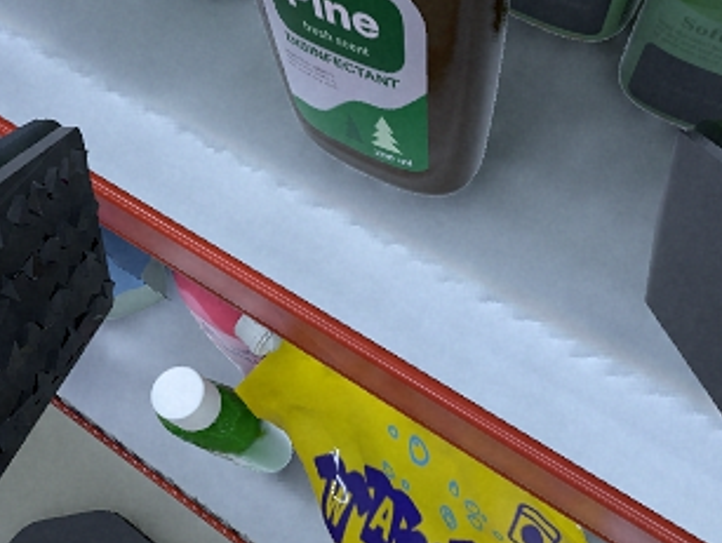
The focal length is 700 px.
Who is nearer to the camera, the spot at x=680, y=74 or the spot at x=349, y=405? the spot at x=680, y=74
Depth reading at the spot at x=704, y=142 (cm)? 7.8cm
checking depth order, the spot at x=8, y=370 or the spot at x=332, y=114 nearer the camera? the spot at x=8, y=370
